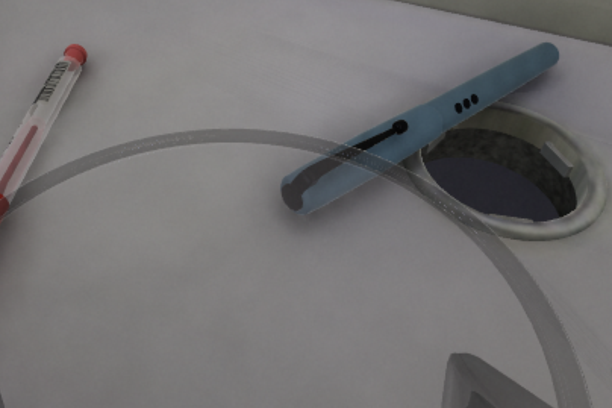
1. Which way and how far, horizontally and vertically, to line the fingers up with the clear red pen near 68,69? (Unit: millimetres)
It needs 53mm left and 1mm up.
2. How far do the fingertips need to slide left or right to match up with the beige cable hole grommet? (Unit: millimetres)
Looks like 125mm right.
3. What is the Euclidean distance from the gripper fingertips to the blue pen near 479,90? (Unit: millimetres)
176mm, roughly.
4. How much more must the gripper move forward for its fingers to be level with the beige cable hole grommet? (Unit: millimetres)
That'd be 146mm.
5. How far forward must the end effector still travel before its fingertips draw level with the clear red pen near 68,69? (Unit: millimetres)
168mm forward.
